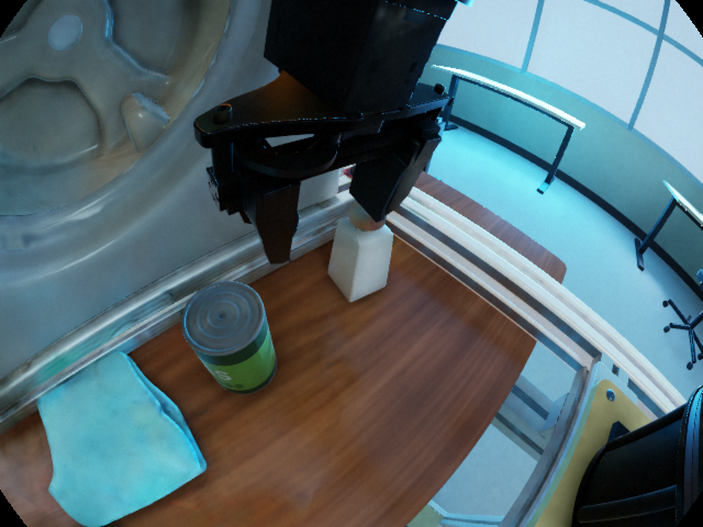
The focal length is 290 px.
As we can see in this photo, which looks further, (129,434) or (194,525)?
(129,434)

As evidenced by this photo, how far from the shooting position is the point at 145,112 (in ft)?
0.446

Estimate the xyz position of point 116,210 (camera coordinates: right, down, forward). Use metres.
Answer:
(-0.146, -0.033, 0.136)

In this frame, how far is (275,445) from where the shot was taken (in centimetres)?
14.1

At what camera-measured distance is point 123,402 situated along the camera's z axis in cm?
12.8

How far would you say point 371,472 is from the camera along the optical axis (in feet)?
0.443

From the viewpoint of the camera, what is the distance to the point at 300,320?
20.5 cm

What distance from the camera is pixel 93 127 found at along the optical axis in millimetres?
154

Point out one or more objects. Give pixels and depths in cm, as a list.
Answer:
- green can (224, 325): 12.9 cm
- white shaker (358, 279): 20.6 cm
- light turquoise folded cloth (101, 445): 10.4 cm

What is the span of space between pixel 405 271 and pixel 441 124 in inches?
9.41

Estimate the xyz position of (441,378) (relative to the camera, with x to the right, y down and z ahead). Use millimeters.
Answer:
(62, 80, 182)

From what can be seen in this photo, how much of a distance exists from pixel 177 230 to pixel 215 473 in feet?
0.486

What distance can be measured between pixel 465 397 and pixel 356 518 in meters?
0.106

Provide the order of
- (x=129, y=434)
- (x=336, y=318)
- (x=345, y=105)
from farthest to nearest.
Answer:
(x=336, y=318) > (x=129, y=434) > (x=345, y=105)

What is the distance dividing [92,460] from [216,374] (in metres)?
0.113

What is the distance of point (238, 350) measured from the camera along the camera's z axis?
0.122 meters

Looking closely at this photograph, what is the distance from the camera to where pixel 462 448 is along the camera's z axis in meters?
0.147

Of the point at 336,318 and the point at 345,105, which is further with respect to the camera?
the point at 336,318
